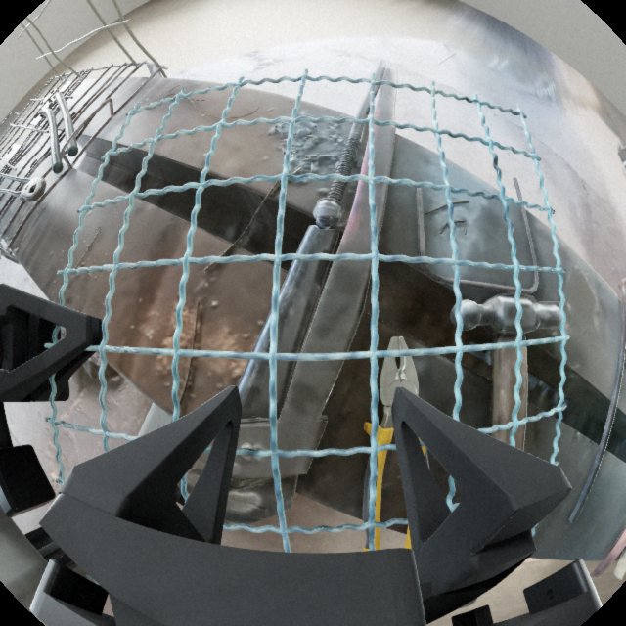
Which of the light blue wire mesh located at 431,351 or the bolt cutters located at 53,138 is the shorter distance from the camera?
the light blue wire mesh
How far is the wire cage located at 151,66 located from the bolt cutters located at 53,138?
8.3 in
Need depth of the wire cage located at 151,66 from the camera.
12.1 in
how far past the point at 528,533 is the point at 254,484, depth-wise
5.6 in
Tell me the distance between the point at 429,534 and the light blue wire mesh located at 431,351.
2.9 in
